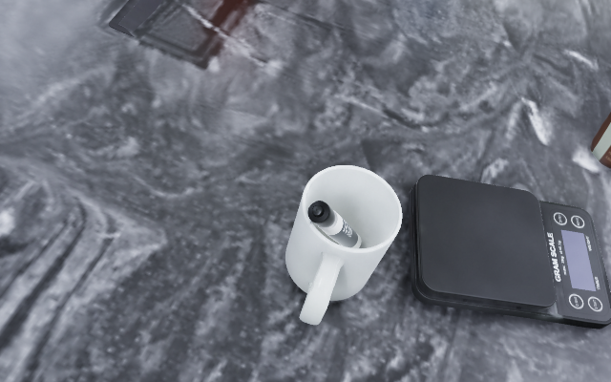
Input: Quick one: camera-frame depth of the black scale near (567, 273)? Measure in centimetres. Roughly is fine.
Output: 58
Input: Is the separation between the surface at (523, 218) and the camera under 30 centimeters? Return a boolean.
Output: false
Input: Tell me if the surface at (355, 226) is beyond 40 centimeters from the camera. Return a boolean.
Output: true
